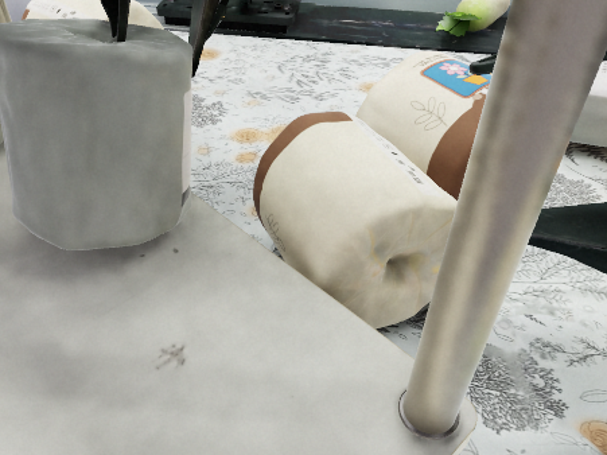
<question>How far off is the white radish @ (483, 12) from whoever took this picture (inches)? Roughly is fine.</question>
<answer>About 29 inches.</answer>
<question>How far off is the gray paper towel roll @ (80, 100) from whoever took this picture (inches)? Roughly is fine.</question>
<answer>About 10 inches.</answer>
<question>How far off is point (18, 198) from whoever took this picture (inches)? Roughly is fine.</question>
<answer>About 12 inches.</answer>
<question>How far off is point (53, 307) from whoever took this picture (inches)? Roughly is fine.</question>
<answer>About 12 inches.</answer>
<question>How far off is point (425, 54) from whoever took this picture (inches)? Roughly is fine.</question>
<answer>About 18 inches.</answer>
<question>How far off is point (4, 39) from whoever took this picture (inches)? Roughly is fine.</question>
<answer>About 10 inches.</answer>
